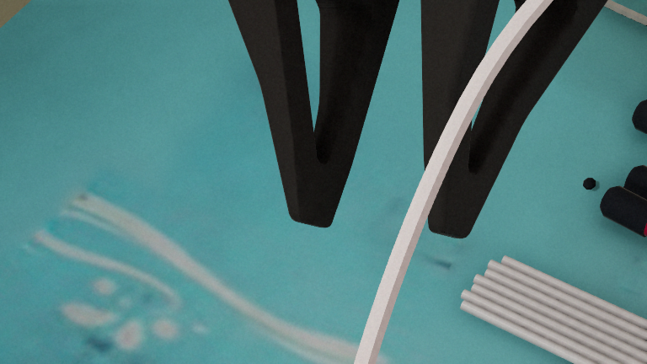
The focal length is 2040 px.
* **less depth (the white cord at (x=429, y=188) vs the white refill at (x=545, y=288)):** white cord
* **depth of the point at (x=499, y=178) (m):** 0.67
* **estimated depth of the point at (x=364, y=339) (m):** 0.36
